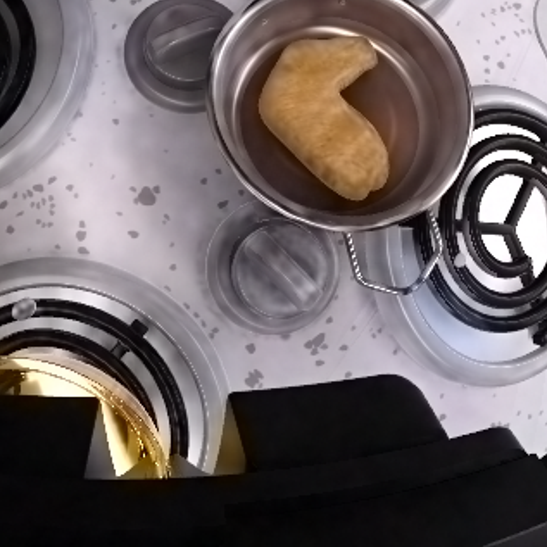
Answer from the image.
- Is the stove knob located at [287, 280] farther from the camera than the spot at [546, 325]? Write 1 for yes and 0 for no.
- 0
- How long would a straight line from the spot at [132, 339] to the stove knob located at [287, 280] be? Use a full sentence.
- The segment joining the spot at [132, 339] and the stove knob located at [287, 280] has a length of 58 mm.
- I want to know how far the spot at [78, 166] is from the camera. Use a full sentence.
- Relative to the camera, the spot at [78, 166] sits at a depth of 200 mm.
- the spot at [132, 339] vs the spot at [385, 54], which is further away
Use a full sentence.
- In this photo, of the spot at [132, 339] and the spot at [385, 54], the more distant one is the spot at [385, 54].
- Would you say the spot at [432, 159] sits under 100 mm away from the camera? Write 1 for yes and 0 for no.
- 0
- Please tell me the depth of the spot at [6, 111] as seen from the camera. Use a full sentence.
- From the lens, the spot at [6, 111] is about 177 mm away.
